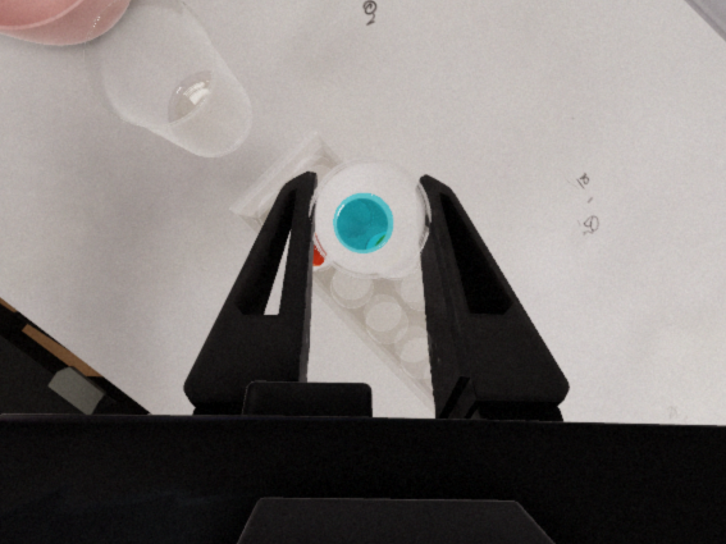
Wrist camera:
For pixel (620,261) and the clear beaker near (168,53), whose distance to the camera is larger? Pixel (620,261)
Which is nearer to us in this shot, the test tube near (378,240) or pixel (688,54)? The test tube near (378,240)
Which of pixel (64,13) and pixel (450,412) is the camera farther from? Pixel (64,13)
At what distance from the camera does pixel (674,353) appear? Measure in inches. 14.7 inches
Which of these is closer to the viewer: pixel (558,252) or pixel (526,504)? Pixel (526,504)
